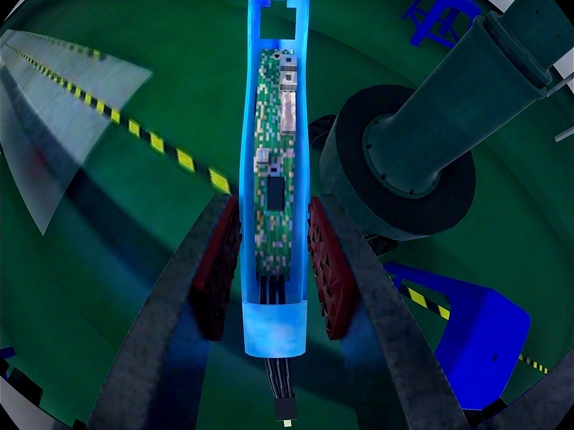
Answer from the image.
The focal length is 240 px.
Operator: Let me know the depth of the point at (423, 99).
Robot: 34.4 cm.
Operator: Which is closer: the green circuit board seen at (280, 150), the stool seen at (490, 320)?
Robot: The green circuit board.
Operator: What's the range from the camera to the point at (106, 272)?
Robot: 71.5 cm.
